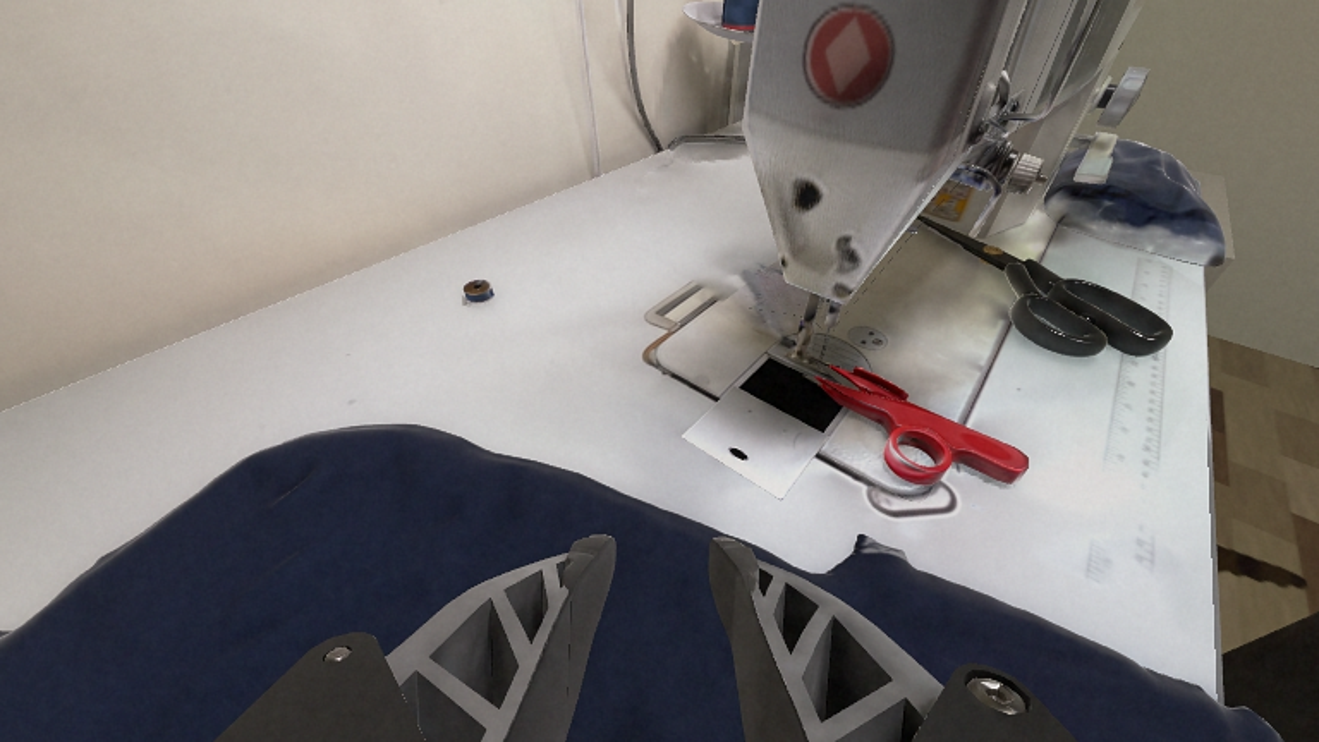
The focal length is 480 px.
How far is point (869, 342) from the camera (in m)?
0.329
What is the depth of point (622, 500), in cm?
22.6
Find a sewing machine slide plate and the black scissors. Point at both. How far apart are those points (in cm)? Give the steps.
Sewing machine slide plate: at (744, 445), depth: about 26.1 cm
Black scissors: at (1074, 308), depth: about 34.4 cm
Difference across the image: about 26.5 cm
Depth difference = 34.4 - 26.1 = 8.3 cm
Total distance = sqrt(difference across the image^2 + depth difference^2) = sqrt(26.5^2 + 8.3^2) = 27.8 cm
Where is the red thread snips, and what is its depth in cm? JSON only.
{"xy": [885, 407], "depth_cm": 26.7}
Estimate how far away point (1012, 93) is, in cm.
20.7
